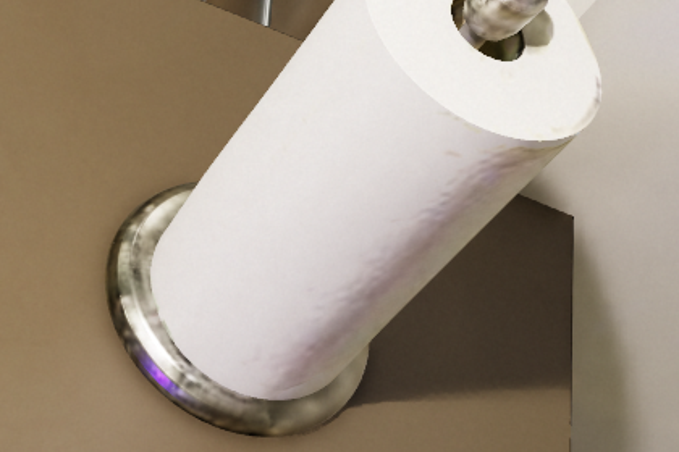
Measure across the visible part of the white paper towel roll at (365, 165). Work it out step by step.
Actual size ≈ 13.6 cm
Endpoints: (276, 77), (455, 254)
Size in the image = sqrt((455 - 276)^2 + (254 - 77)^2) = 252 px
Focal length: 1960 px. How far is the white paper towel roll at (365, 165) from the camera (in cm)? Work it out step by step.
Distance from the camera = focal length * actual size / size in the image = 1960 * 13.6 / 252 = 105.8 cm
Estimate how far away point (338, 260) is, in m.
1.051
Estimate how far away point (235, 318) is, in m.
1.115
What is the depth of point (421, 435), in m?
1.234
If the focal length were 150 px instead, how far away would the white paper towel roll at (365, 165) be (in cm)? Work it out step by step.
Distance from the camera = focal length * actual size / size in the image = 150 * 13.6 / 252 = 8.1 cm
